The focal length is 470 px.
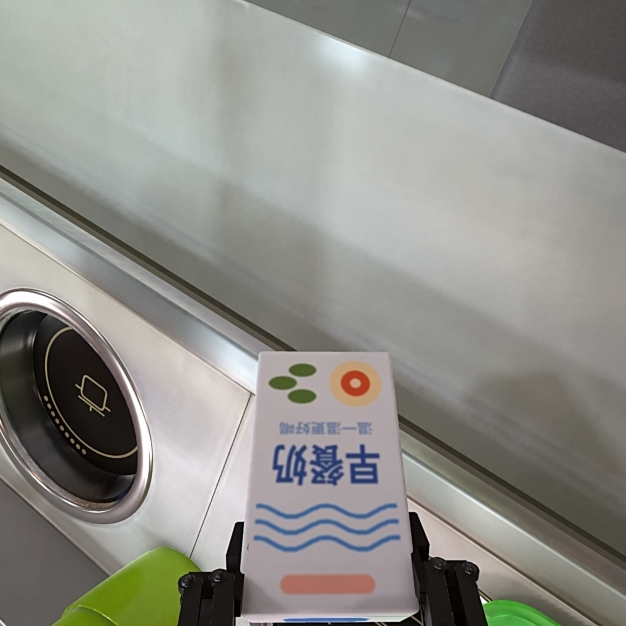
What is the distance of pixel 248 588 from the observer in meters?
0.161

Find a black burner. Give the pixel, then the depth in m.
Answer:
(16,421), 0.503 m

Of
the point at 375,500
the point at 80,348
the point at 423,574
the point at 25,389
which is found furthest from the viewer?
the point at 25,389

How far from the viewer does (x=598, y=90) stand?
0.704 metres

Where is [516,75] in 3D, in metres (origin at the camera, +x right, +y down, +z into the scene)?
(0.327, -0.382, 0.747)

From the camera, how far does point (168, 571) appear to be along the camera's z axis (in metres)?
0.390

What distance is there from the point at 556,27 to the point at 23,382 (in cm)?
87.4

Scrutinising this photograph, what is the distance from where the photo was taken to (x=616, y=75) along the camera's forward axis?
69.0 cm

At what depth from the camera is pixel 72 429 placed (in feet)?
1.680

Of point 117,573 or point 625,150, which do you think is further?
point 625,150

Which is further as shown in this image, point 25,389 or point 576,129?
point 576,129

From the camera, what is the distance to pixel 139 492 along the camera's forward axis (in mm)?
415

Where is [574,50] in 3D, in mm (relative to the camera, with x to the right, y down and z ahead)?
(397, -398, 705)

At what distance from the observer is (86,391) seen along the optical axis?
1.582 ft

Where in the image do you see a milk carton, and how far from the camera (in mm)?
(342, 551), 168 mm

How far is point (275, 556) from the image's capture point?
0.167m

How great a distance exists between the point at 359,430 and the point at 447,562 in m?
0.057

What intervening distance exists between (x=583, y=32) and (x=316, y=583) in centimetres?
84.2
